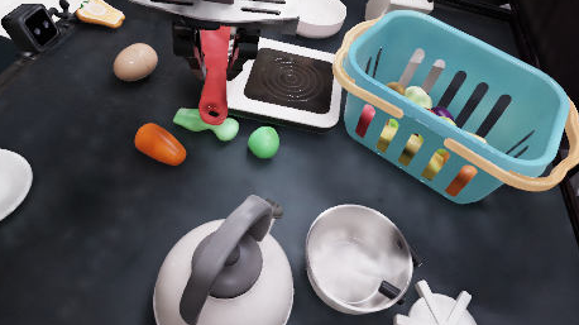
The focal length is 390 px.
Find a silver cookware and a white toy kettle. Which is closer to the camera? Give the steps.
Silver cookware: pixel (354, 248), depth ≈ 41.4 cm
White toy kettle: pixel (259, 321), depth ≈ 30.5 cm
Compare the depths: 30.5 < 41.4
Closer to the camera: white toy kettle
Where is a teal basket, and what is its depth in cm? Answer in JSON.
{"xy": [477, 60], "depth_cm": 49.9}
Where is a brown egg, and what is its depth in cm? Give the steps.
Position in the image: (138, 66)
Edge pixels: (119, 78), (151, 46)
Apparent span = √((151 − 119)² + (78 − 46)²) = 45 px
Actual span ≈ 5.7 cm
Distance = focal length × actual span ÷ apparent span = 390 × 5.7 ÷ 45 = 49.4 cm
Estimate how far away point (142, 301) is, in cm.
34.7
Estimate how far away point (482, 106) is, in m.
0.521
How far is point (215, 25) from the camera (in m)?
0.341
